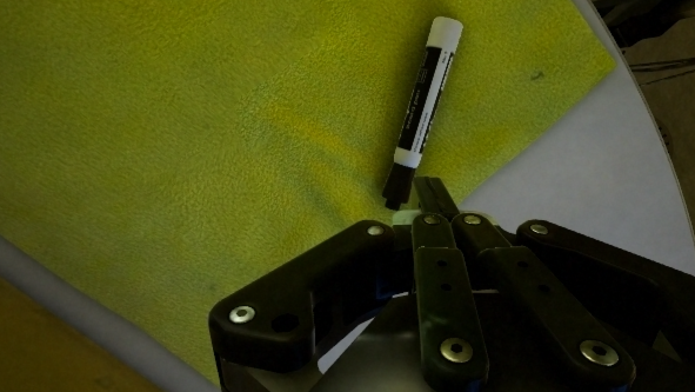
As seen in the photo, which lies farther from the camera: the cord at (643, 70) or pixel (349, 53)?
It would be the cord at (643, 70).
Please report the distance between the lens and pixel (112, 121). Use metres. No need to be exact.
It's roughly 0.25m from the lens.
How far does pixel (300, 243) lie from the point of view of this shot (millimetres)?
Estimated at 280mm.
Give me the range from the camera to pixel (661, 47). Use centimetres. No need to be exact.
101cm, roughly.
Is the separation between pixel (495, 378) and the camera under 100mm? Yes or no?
yes
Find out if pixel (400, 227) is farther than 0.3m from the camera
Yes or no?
no
